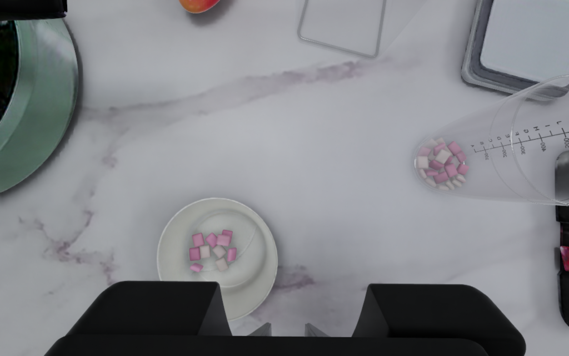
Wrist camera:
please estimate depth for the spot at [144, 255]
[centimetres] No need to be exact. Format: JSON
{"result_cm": 32}
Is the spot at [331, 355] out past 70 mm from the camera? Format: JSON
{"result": false}
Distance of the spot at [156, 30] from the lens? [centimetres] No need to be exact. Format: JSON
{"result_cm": 33}
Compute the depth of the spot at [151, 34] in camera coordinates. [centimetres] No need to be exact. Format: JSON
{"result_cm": 33}
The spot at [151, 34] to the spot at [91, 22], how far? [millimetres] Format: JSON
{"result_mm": 73}
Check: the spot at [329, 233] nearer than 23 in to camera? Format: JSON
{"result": true}
